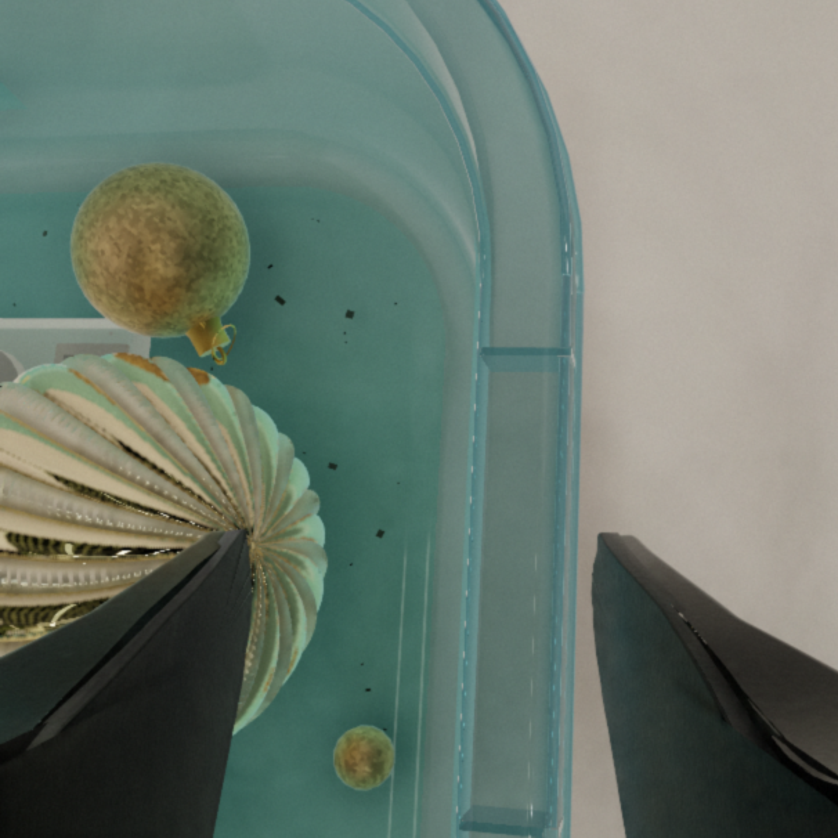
(1) How far are you from the small gold glitter ball at pixel column 179, row 264? Measure from the fingertips.
Solution: The fingertips are 4 in from the small gold glitter ball at pixel column 179, row 264.
(2) How far are you from point column 638, row 499? Measure from the fingertips.
Solution: The fingertips are 4 in from point column 638, row 499.
(3) How far are you from point column 602, row 28? Measure from the fingertips.
Solution: The fingertips are 6 in from point column 602, row 28.
(4) How far are you from point column 703, row 429? Measure from the fingertips.
Solution: The fingertips are 4 in from point column 703, row 429.
